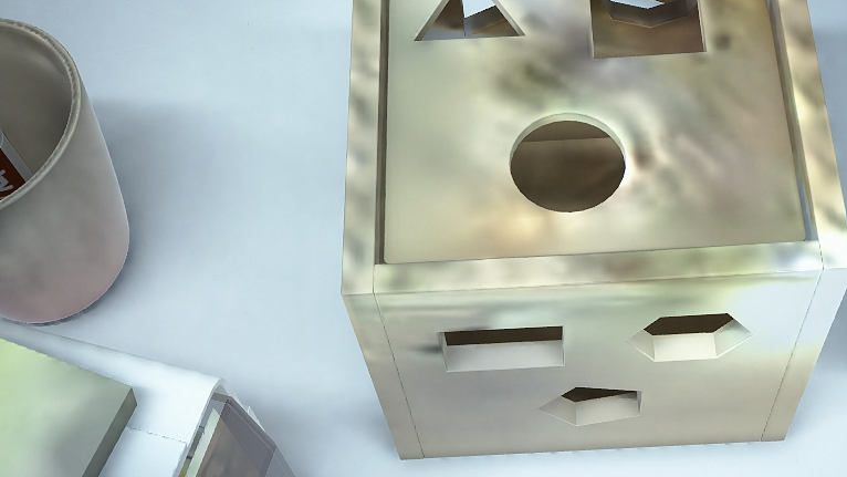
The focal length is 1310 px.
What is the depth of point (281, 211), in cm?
53.2
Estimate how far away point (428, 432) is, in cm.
45.4
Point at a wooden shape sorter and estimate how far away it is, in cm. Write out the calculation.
Location: (703, 109)
Edges: (387, 102), (780, 82)
Size in the image = sqrt((780 - 387)^2 + (102 - 82)^2) = 394 px
Actual size ≈ 11.9 cm
Depth = focal length * actual size / size in the image = 1310 * 11.9 / 394 = 39.6 cm
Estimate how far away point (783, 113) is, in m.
0.39
